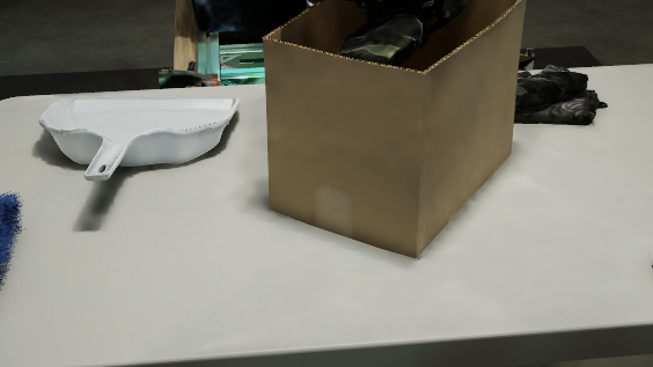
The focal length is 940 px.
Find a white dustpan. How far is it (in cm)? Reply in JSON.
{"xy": [159, 122], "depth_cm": 127.5}
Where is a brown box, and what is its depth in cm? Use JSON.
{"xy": [362, 152], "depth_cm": 96.3}
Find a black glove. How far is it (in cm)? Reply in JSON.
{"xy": [564, 82], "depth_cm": 129.4}
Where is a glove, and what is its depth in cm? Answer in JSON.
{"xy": [582, 108], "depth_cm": 128.1}
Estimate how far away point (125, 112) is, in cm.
128.8
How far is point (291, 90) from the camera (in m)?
0.984
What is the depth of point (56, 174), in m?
1.158
